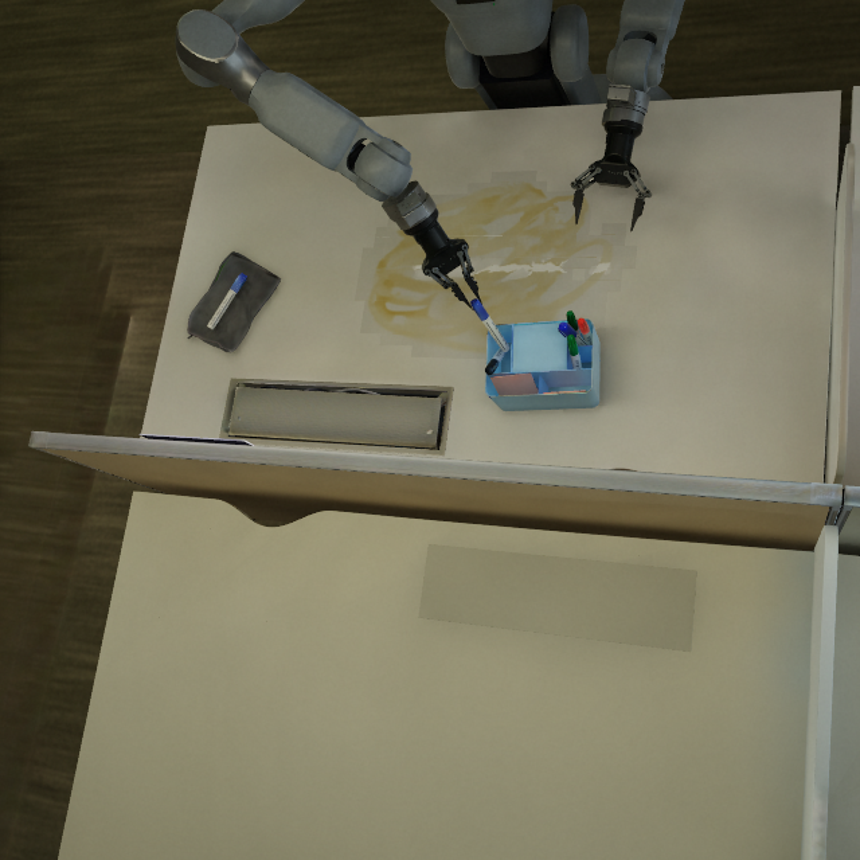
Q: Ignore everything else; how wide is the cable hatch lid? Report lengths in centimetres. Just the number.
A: 10
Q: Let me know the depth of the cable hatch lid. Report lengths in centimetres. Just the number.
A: 197
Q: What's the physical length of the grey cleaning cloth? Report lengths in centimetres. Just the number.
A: 21
